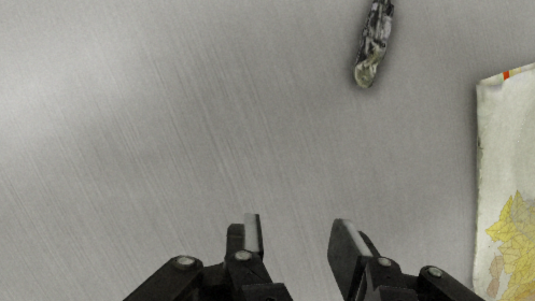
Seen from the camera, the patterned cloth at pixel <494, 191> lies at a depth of 31.2cm.
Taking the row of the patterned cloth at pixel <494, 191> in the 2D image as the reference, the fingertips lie below it.
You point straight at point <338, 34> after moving 5.4cm to the right and 9.9cm up.
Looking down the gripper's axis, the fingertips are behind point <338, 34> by 14.7cm.
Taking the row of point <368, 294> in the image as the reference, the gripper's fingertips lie above it.
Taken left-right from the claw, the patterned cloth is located 24.7cm to the right.
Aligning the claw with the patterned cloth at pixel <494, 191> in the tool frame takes 24.7cm to the right and 3.2cm down.
